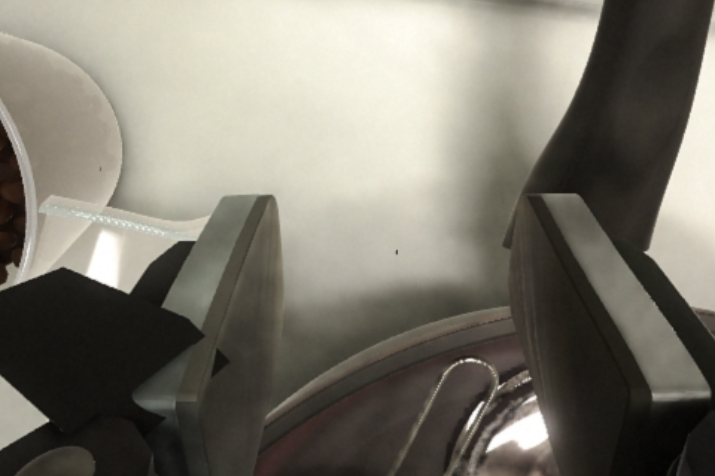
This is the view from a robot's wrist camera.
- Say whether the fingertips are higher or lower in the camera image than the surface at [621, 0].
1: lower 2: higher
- 1
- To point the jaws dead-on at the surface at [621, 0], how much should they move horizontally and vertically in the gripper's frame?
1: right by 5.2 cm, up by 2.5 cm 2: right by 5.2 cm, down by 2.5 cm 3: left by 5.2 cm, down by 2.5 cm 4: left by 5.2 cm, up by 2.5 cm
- 1
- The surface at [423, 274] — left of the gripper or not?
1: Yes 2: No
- 2
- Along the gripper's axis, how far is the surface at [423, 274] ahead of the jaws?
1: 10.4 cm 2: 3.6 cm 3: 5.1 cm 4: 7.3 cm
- 1
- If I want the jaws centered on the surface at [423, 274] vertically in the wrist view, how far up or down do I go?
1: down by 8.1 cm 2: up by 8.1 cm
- 1
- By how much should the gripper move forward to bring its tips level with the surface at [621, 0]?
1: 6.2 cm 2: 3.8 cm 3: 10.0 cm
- 1
